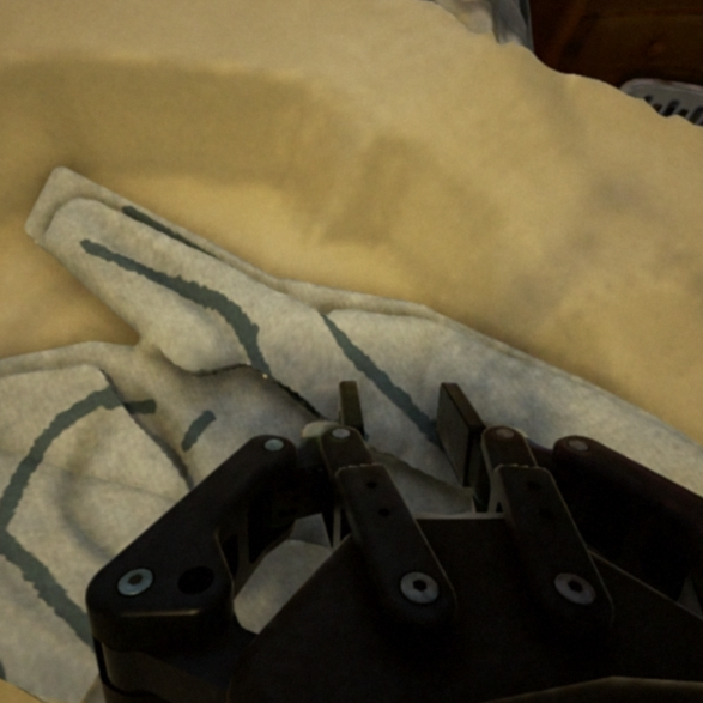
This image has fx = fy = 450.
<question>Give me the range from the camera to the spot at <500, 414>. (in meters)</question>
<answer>0.185 m</answer>
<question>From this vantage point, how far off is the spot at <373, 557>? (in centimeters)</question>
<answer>7.6 cm</answer>
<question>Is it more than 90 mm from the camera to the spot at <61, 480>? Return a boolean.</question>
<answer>true</answer>
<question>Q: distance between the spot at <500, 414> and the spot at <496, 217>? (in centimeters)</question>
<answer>9.8 cm</answer>
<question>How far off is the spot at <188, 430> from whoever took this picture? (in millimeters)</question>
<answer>181 mm</answer>
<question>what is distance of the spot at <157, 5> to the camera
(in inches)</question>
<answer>8.7 in</answer>
